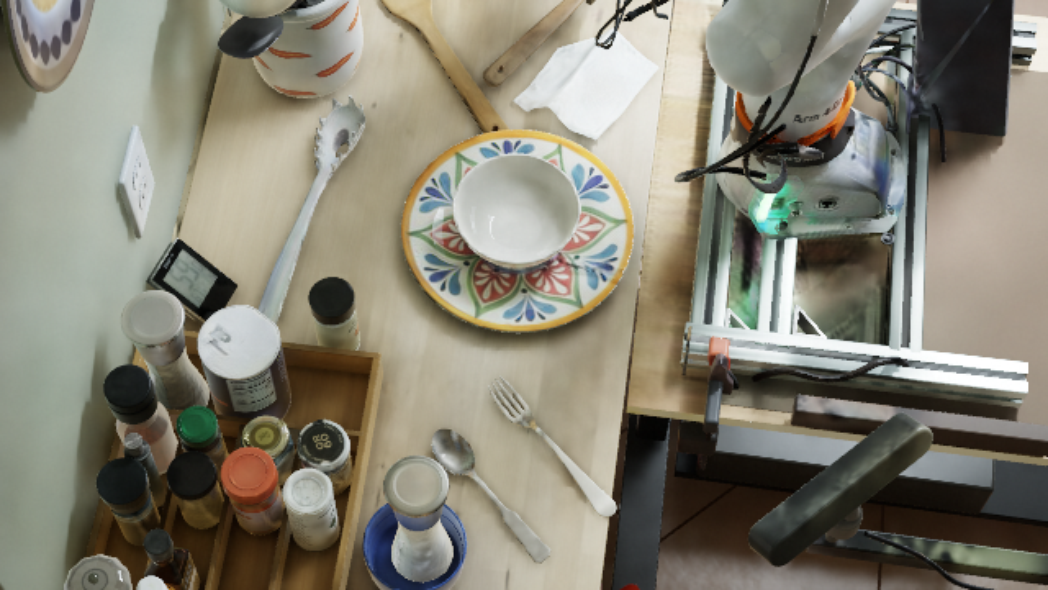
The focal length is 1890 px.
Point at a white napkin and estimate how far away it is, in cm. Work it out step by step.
Position in the image: (600, 94)
Opposite edges: (553, 55), (621, 114)
Size in pixels = sqrt((621 - 553)**2 + (114 - 55)**2) = 90 px
Actual size ~ 11.3 cm
Depth = focal length * actual size / size in pixels = 1890 * 11.3 / 90 = 237.3 cm
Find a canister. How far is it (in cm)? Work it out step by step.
Position in the image: (236, 366)
Opposite edges: (204, 372), (283, 357)
Size in pixels = sqrt((283 - 204)**2 + (372 - 357)**2) = 80 px
Actual size ~ 8.2 cm
Depth = focal length * actual size / size in pixels = 1890 * 8.2 / 80 = 193.7 cm
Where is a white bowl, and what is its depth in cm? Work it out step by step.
Position in the image: (521, 207)
Opposite edges: (451, 210), (581, 210)
Size in pixels = 581 - 451 = 130 px
Actual size ~ 14.6 cm
Depth = focal length * actual size / size in pixels = 1890 * 14.6 / 130 = 212.3 cm
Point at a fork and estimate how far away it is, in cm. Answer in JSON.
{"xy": [591, 489], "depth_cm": 202.8}
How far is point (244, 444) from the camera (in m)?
1.96
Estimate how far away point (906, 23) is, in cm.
235.0
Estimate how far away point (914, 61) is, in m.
2.26
